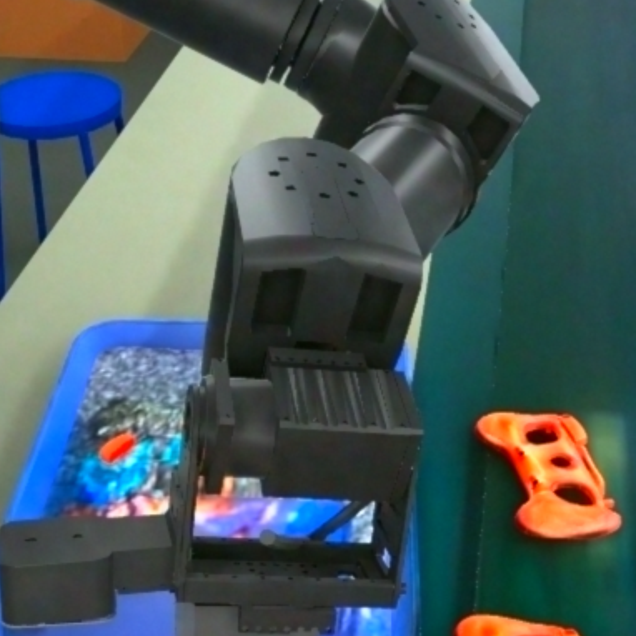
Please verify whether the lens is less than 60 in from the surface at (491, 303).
yes
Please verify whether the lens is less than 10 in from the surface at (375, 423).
no
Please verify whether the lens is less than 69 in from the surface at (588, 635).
yes
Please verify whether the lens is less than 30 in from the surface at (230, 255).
yes
